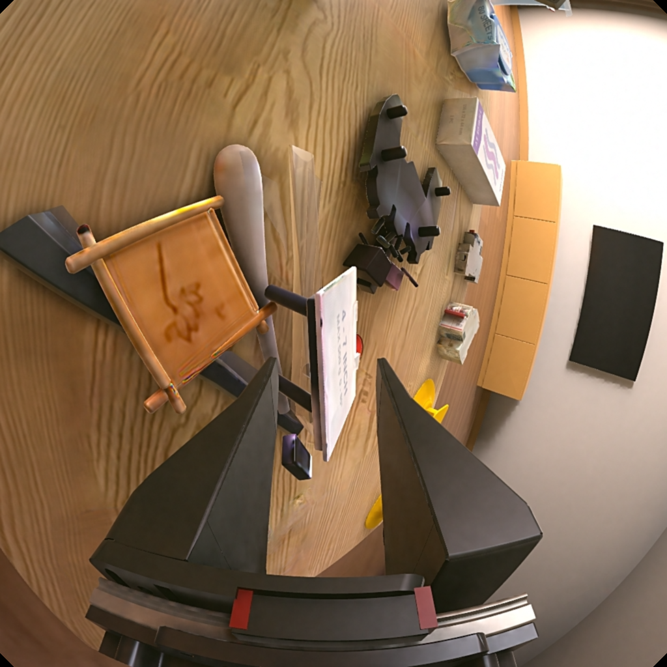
which one closer to camera, the black blocky gadget at (366,256) or the white printed box at (337,303)?
A. the black blocky gadget
B. the white printed box
Answer: B. the white printed box
how far away is point (266,512) from the white printed box at (337,303)
A. 205 mm
B. 393 mm
C. 107 mm
Answer: C. 107 mm
I want to know how far point (255,323) is from the camera.
A. 161 mm
B. 74 mm
Answer: A. 161 mm
Which sits closer to the camera, the small bamboo stand at (148,277) or the wide white circuit breaker at (462,322), in this frame?
A. the wide white circuit breaker
B. the small bamboo stand
Answer: B. the small bamboo stand
Tell me how far into the scene the wet wipes pack at (483,46) sits, measured from the camera.
A. 142 mm
B. 251 mm
C. 45 mm
D. 80 mm
Answer: B. 251 mm
Estimate the distance that separates the wide white circuit breaker at (462,322) and the black blocky gadget at (366,256).
A. 140 mm
B. 382 mm
C. 85 mm
D. 231 mm
Answer: D. 231 mm
Where along the depth axis is point (381,333), counting from the camera?
A. 1285 mm
B. 309 mm
C. 630 mm
Answer: B. 309 mm
